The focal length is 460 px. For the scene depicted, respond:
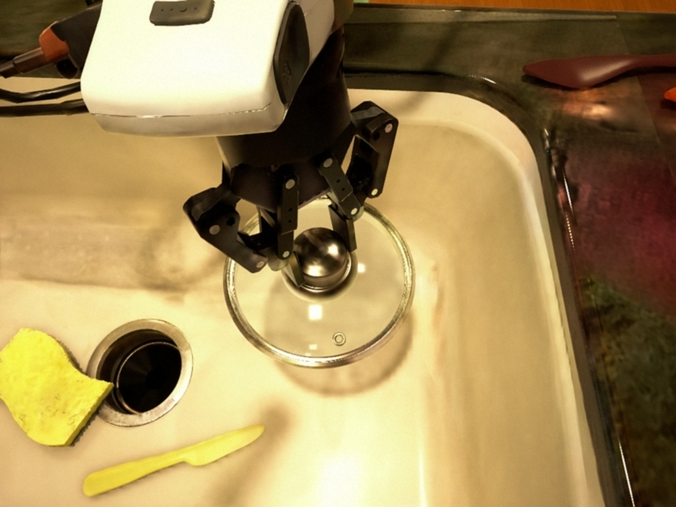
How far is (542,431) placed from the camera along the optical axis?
1.030ft

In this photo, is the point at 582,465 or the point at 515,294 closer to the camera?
the point at 582,465

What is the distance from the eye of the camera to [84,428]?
1.512 ft

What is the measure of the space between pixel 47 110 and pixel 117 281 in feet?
1.21

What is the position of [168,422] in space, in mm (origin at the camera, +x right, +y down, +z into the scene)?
(-173, 172, 465)

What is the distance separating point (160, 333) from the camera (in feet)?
1.68

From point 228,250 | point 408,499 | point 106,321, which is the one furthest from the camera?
point 106,321

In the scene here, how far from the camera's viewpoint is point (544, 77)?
0.36m

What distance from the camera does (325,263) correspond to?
32.8 centimetres

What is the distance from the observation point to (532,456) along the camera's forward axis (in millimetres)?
319

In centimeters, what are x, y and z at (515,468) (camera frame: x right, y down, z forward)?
(13.1, 15.9, 33.7)

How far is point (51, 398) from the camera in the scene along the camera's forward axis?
0.45 meters

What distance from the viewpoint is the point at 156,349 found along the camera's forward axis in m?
0.54

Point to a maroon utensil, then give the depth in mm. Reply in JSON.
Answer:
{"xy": [599, 71], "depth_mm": 363}

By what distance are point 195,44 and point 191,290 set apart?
0.42m

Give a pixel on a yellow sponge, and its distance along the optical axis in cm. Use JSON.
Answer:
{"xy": [54, 386], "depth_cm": 45.6}

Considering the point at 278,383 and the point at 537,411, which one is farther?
the point at 278,383

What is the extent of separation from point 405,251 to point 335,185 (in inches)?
4.75

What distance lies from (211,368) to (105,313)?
5.50 inches
